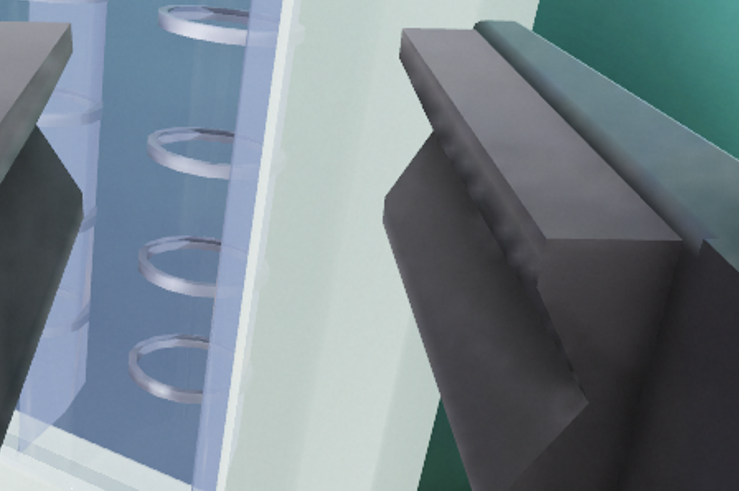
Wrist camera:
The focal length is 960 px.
Question: Vertically, in the gripper's view, how far is the silvery ring at (190, 396) from the jaws' center line in mm? Count up as positive.
Answer: -76

Question: how far is the point at (644, 56) away from the gripper tips
Measure in mm.
Answer: 93

Question: Tell me the sideways offset of the silvery ring at (190, 396) relative to the end effector. Measure in mm. Count left as positive.
Answer: 9

Question: How much does the wrist need to advance for the fingertips to be even with the silvery ring at (190, 396) in mm?
Answer: 62

